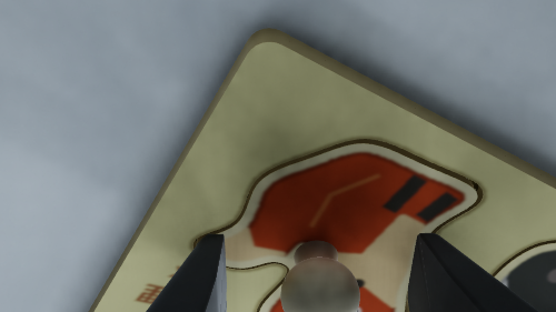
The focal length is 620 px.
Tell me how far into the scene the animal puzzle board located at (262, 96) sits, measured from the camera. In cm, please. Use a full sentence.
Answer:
The animal puzzle board located at (262, 96) sits 8.8 cm from the camera.
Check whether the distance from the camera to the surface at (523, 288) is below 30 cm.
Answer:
Yes.
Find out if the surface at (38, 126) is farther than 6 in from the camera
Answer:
No.
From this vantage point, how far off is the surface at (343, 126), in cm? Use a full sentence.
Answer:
Looking through the camera, the surface at (343, 126) is about 9.1 cm away.
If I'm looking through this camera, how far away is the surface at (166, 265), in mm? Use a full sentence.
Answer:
The surface at (166, 265) lies at roughly 106 mm from the camera.
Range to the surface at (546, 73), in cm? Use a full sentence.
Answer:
The surface at (546, 73) appears at a camera distance of 9.4 cm.
